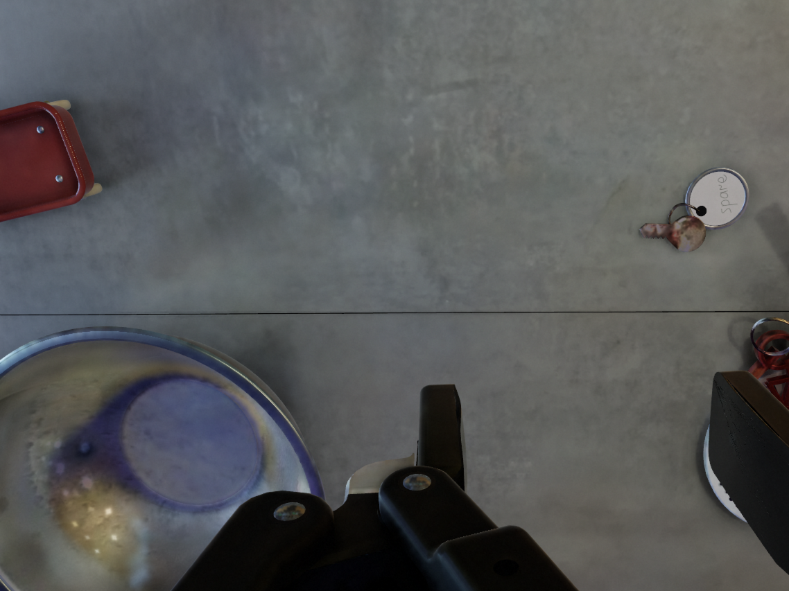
**Does the TCP fall short of the key at <730, 197> after 20 cm along its heading? Reply YES or NO.**
YES

**For alignment with the key at <730, 197>, what lateral step should the arm take? Reply in plain English.**
Roughly 12.3 cm to the right for the key at <730, 197>.

**Q: lateral offset of the small red trinket at <763, 362> from the end effector's fingertips. Reply in plain English.**
Roughly 14.6 cm to the right for the small red trinket at <763, 362>.

**What's the lateral misalignment of the point at <640, 556> relative to the jaws? Reply in plain English.**
For the point at <640, 556>: 9.6 cm to the right.

**Up-down offset from the TCP line to the point at <481, 491>, per the wrist camera? Reply in plain English.**
Looks like 17.7 cm down.

